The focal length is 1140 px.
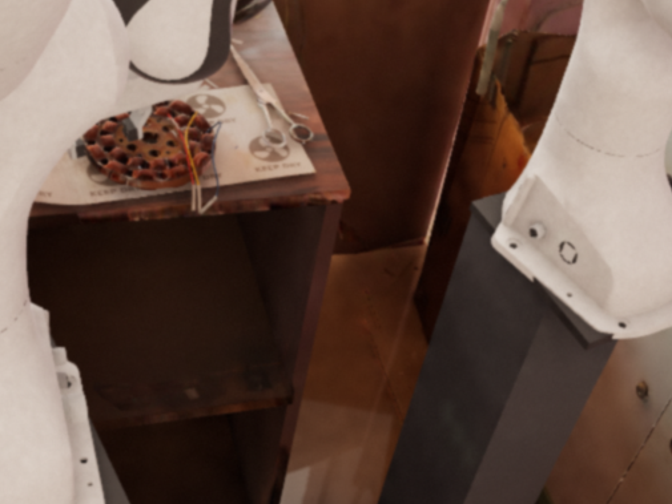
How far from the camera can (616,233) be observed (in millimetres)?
1056

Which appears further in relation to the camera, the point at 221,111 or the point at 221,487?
the point at 221,487

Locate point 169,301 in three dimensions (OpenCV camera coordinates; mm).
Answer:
(-216, 64, 1478)

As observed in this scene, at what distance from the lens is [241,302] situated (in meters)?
1.50

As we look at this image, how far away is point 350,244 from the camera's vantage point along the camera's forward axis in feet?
7.22

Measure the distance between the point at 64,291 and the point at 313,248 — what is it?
1.286ft

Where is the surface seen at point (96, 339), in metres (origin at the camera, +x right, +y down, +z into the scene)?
(-0.298, 0.109, 1.415)

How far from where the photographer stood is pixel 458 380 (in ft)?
4.33

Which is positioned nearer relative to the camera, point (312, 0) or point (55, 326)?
point (55, 326)

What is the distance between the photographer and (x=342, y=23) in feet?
5.87

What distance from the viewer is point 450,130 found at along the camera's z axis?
2099mm

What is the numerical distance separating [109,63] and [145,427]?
1172 millimetres

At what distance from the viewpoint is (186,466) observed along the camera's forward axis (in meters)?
1.74

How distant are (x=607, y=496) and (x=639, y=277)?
533 mm

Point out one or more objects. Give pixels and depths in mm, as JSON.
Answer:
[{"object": "hose", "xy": [491, 49], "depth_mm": 1684}, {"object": "metal scissors", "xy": [261, 97], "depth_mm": 1239}]

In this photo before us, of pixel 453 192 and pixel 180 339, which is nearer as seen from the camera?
pixel 180 339

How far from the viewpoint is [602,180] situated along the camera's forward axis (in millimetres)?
1056

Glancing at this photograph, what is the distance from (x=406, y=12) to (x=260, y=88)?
0.65 meters
